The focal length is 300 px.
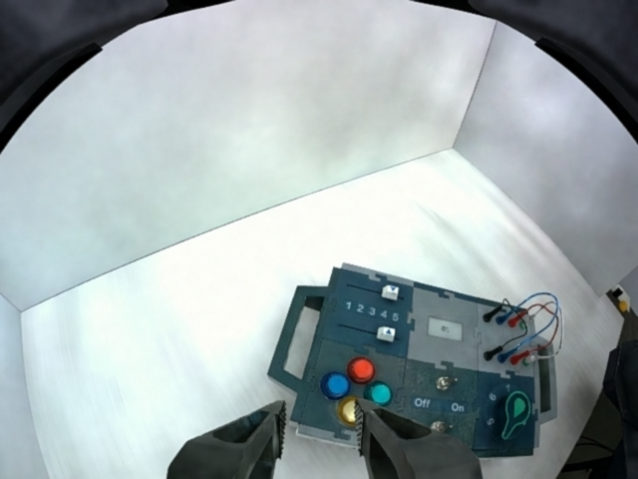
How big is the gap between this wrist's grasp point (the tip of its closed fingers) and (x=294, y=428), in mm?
255

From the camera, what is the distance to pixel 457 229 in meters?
0.583

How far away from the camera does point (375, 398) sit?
27.4 centimetres

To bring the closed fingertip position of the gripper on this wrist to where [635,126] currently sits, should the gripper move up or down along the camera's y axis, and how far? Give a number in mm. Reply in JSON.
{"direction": "up", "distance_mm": 89}

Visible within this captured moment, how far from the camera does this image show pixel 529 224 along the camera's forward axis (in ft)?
2.067

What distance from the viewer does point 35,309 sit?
0.354 metres

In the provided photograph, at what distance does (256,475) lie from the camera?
91 millimetres

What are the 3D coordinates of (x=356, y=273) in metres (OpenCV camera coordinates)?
(0.049, 0.045, 0.383)

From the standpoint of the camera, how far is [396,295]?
354 mm

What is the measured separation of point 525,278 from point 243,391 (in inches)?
22.62

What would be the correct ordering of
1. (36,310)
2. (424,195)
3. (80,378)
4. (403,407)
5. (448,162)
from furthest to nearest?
(448,162) > (424,195) > (36,310) > (80,378) > (403,407)

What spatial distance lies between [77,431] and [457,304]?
0.576 metres

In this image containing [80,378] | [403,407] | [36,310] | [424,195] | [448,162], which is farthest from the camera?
[448,162]

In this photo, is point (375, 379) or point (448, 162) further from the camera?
point (448, 162)

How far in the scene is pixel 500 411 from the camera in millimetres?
263

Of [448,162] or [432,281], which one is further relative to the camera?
[448,162]

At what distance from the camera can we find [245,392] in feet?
1.147

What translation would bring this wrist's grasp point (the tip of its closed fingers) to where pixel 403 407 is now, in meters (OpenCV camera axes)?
(0.091, 0.099, 0.148)

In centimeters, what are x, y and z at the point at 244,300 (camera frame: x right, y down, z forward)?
(-11.3, 9.4, 43.6)

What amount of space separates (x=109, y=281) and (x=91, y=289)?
3.9cm

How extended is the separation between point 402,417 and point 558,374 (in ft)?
1.760

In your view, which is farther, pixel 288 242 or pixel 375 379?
pixel 288 242

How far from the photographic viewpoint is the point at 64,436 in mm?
247

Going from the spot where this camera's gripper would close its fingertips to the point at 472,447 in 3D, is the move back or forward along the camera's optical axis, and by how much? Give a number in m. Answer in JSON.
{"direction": "forward", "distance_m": 0.116}

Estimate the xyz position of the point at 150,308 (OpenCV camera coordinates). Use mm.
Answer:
(-265, 109, 404)

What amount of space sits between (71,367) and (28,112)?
1.713 ft

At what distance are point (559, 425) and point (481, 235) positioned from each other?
0.428 m
